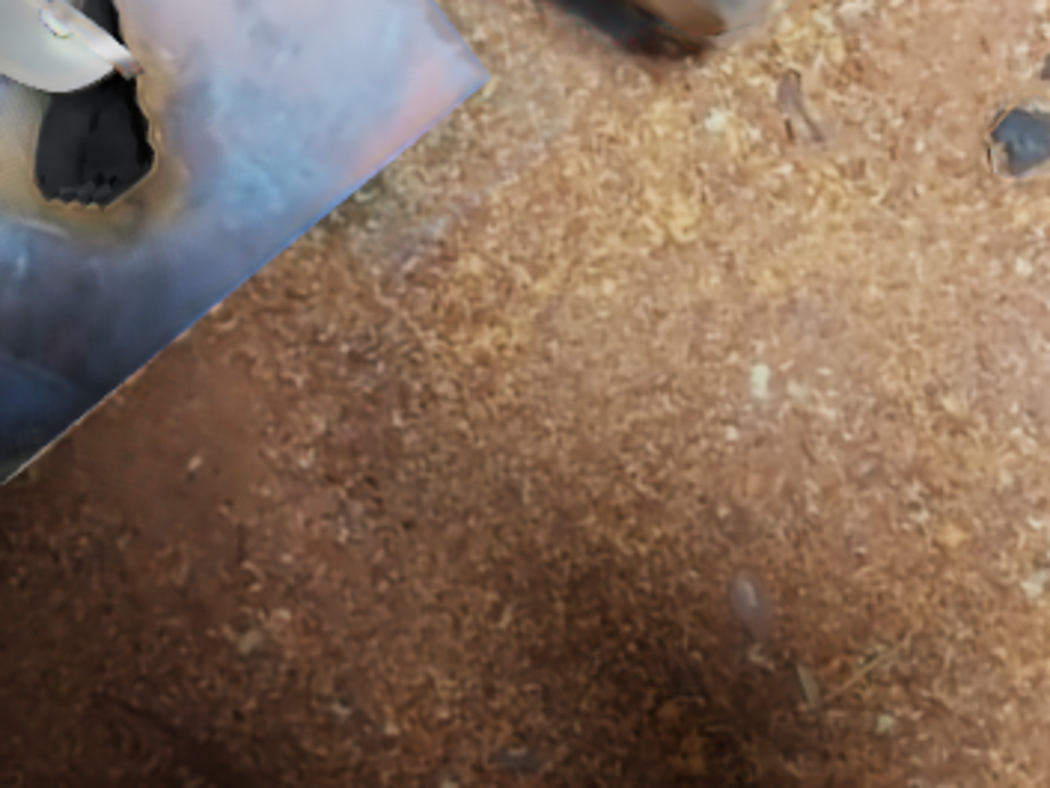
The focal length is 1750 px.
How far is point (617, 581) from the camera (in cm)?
46.0
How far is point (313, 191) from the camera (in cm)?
24.4
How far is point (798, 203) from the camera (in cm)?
46.7
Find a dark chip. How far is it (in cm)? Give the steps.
Pixel: (1009, 153)
Opposite edges: (1029, 98), (1029, 174)
Size in the image = 174 - 98 = 76 px
Physical size ≈ 2.0 cm
Distance from the camera = focal length × physical size / size in the image = 1750 × 2.0 / 76 = 46.1 cm
